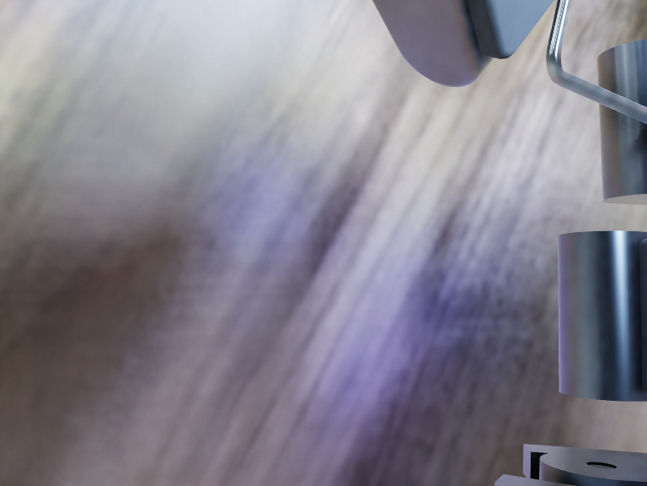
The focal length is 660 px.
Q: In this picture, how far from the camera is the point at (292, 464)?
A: 140 mm from the camera.
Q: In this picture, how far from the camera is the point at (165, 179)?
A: 134 mm from the camera.
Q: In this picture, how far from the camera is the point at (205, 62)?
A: 137 mm from the camera.
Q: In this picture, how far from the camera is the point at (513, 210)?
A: 157 mm from the camera.
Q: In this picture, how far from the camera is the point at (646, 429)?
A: 167 mm from the camera.
